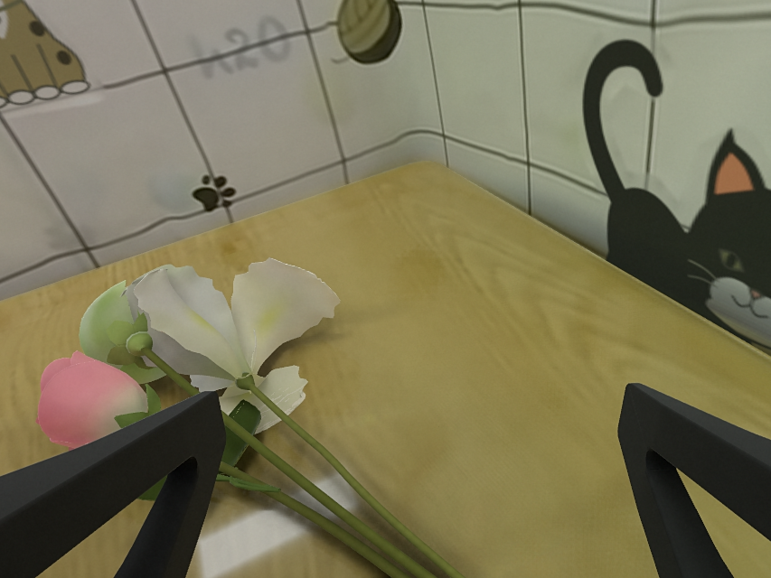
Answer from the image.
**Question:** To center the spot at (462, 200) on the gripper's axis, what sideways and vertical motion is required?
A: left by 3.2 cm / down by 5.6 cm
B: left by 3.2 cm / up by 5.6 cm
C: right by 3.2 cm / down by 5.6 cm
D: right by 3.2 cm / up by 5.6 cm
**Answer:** C

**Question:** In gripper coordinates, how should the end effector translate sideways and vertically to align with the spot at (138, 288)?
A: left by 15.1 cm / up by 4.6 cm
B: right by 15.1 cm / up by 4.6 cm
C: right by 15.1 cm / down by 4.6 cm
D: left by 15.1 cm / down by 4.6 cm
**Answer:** D

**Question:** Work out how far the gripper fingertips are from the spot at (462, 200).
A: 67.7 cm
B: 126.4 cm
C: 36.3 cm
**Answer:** C

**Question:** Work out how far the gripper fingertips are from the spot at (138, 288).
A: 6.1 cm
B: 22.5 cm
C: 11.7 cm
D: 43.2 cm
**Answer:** B

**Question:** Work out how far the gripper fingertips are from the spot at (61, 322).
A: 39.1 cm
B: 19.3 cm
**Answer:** A

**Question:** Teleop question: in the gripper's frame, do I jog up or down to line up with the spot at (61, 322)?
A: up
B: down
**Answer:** B

